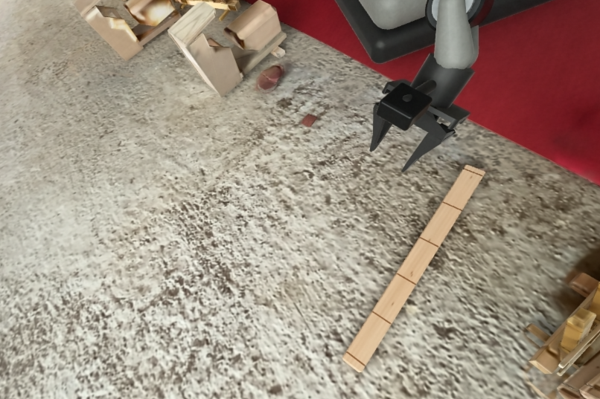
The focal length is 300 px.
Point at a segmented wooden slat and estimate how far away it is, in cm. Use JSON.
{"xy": [360, 359], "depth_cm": 48.2}
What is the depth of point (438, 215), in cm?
54.1
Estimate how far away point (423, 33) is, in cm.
64.1
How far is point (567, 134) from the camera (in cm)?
55.8
